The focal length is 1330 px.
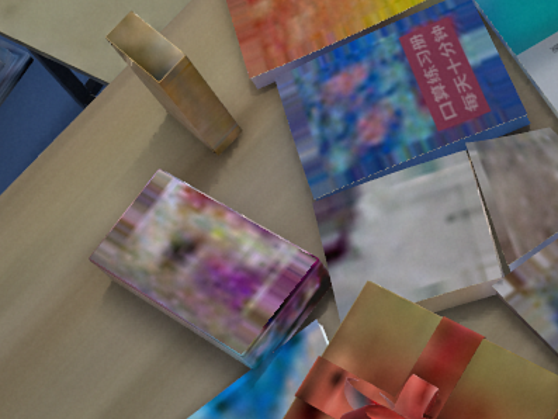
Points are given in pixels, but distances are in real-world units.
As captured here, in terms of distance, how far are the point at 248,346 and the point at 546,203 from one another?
0.988ft

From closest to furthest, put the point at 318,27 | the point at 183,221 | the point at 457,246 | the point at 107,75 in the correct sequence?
1. the point at 457,246
2. the point at 183,221
3. the point at 318,27
4. the point at 107,75

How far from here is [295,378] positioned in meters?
1.221

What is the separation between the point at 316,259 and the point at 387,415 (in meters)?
0.217

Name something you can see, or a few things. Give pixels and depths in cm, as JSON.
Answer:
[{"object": "small patterned box", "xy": [239, 267], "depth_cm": 124.3}, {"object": "blue booklet", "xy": [408, 117], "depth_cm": 128.0}]

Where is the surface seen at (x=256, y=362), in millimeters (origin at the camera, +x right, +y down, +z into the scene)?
(-21, 141, 1228)

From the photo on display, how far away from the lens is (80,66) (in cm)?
183.7

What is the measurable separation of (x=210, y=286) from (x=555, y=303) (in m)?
0.318

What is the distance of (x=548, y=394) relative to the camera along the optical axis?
1.033m

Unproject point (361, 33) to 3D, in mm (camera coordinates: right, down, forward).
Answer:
(85, -180, 1355)

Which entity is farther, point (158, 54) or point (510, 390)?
point (158, 54)

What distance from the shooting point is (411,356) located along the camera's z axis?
1083 mm

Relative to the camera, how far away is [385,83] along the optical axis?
130.4 cm

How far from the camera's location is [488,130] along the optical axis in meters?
1.259

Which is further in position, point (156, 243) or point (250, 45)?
point (250, 45)

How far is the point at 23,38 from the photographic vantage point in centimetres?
189.1

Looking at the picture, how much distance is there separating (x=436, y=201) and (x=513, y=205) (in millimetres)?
72

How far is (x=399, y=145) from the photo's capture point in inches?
50.09
